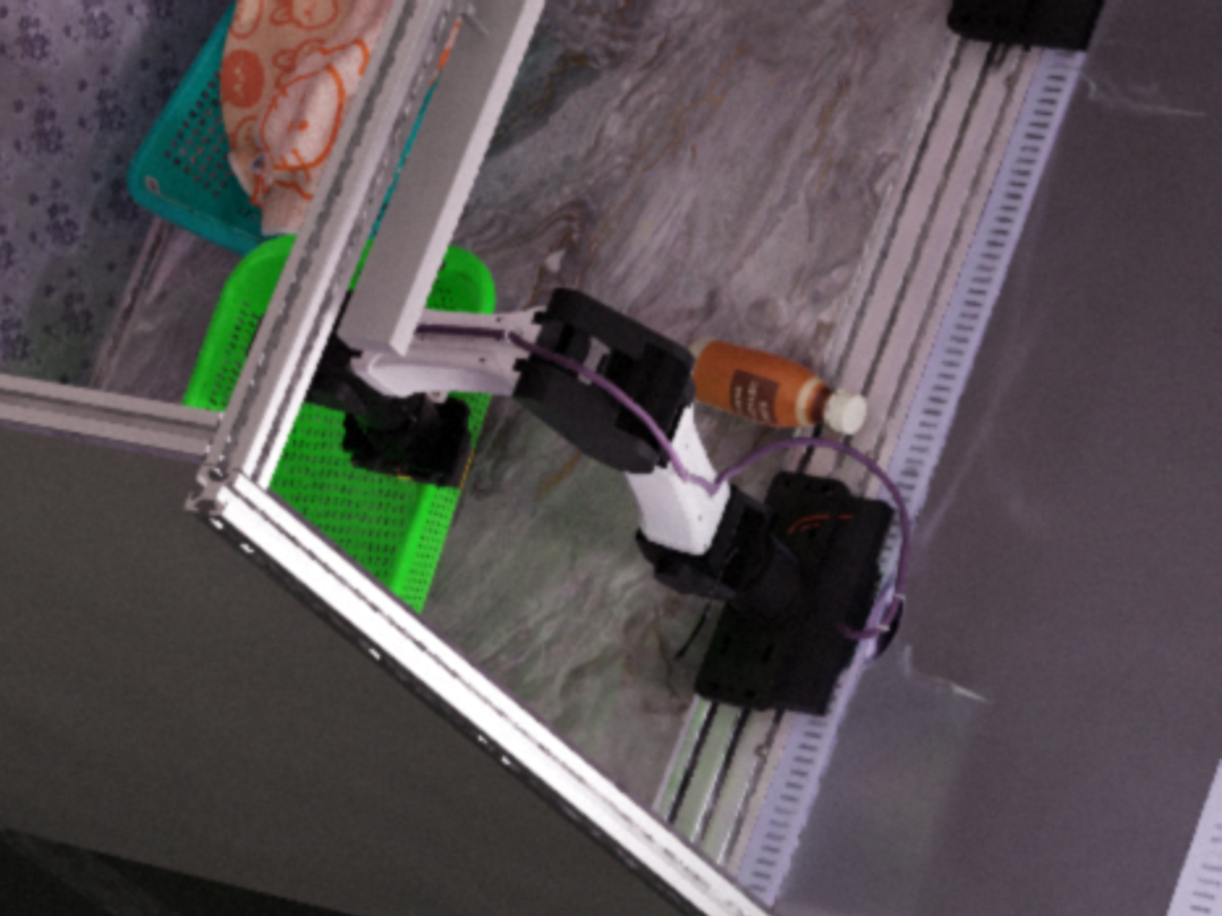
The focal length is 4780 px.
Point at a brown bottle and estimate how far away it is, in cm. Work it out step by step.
Pixel: (773, 388)
Edge pixels: (745, 418), (767, 351)
Apparent size = √((767 - 745)² + (418 - 351)²) = 71 px
Actual size ≈ 5.7 cm
Depth = focal length · actual size / apparent size = 4780 · 5.7 / 71 = 383.7 cm
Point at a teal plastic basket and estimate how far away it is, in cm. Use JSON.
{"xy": [155, 187], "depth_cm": 424.5}
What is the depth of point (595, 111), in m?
4.146
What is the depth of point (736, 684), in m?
3.799
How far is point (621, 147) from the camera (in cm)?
411.5
